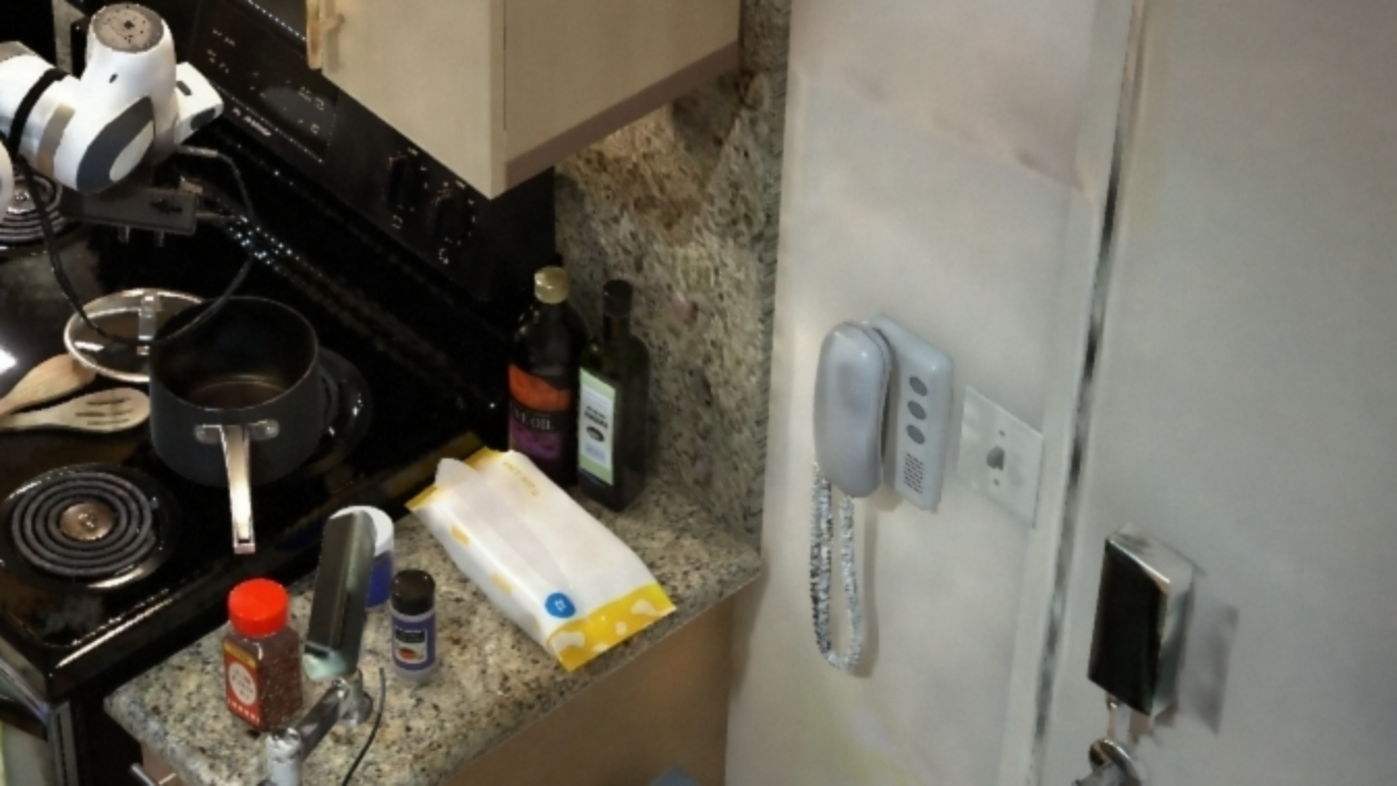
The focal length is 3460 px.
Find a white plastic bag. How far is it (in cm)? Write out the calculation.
Pixel: (552, 538)
Edges: (495, 606), (582, 508)
Size in pixels = √((582 − 495)² + (606 − 508)²) = 131 px
True size ≈ 13.6 cm
Distance from the camera = focal length × true size ÷ size in pixels = 3460 × 13.6 ÷ 131 = 359.2 cm
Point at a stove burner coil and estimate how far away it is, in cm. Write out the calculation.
Pixel: (88, 519)
Edges: (14, 541), (157, 507)
Size in pixels = √((157 − 14)² + (541 − 507)²) = 147 px
True size ≈ 14.8 cm
Distance from the camera = focal length × true size ÷ size in pixels = 3460 × 14.8 ÷ 147 = 348.4 cm
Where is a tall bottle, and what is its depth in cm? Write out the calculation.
Pixel: (604, 407)
Edges: (578, 410), (648, 413)
Size in pixels = √((648 − 578)² + (413 − 410)²) = 70 px
True size ≈ 7.1 cm
Distance from the camera = focal length × true size ÷ size in pixels = 3460 × 7.1 ÷ 70 = 350.9 cm
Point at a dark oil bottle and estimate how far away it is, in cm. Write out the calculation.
Pixel: (542, 339)
Edges: (509, 388), (578, 395)
Size in pixels = √((578 − 509)² + (395 − 388)²) = 69 px
True size ≈ 7.1 cm
Distance from the camera = focal length × true size ÷ size in pixels = 3460 × 7.1 ÷ 69 = 356.0 cm
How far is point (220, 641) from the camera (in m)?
3.391
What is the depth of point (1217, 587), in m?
2.989
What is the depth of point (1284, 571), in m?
2.914
